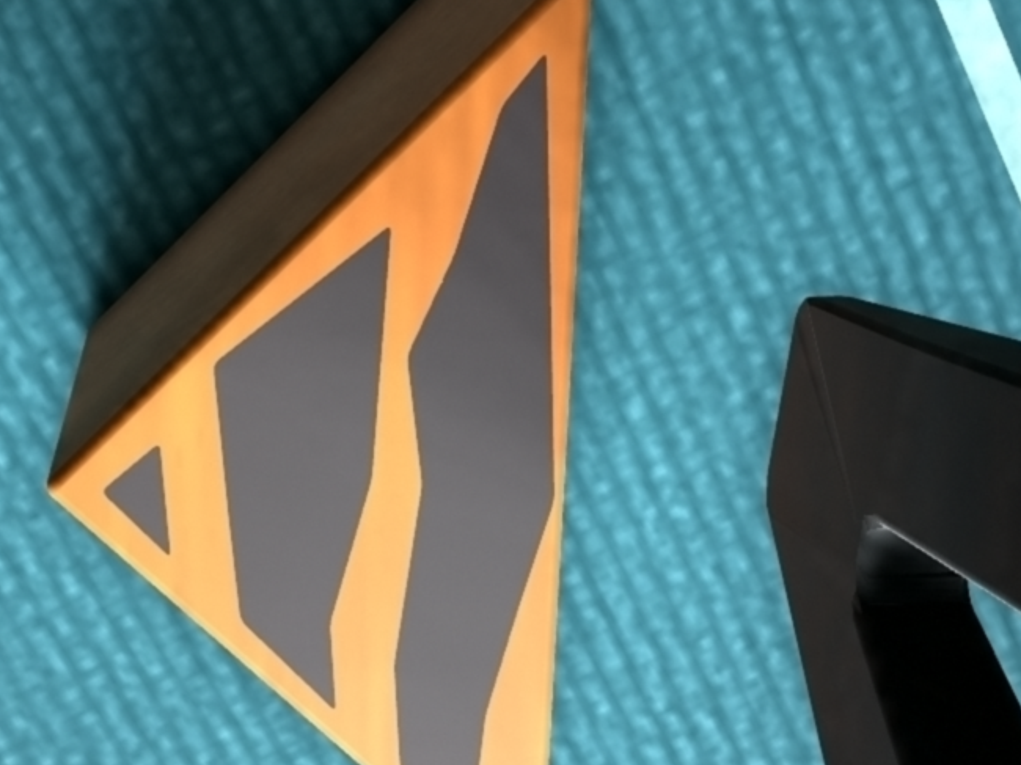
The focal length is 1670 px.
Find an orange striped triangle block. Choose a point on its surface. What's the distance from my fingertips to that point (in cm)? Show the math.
Where the fingertips would meet: at (342, 396), depth ~ 9.8 cm
Orange striped triangle block: at (412, 346), depth ~ 9.2 cm
Forward = object depth - fingertip depth = 9.2 - 9.8 = -0.6 cm
Right of the fingertips ~ 0.4 cm
Down from the fingertips ~ -0.3 cm
Straight-line distance = sqrt(forward**2 + right**2 + down**2) = sqrt((-0.6)**2 + 0.4**2 + (-0.3)**2) = 0.8 cm
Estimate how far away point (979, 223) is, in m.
0.12
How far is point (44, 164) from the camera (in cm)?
11.6
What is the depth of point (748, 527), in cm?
12.6
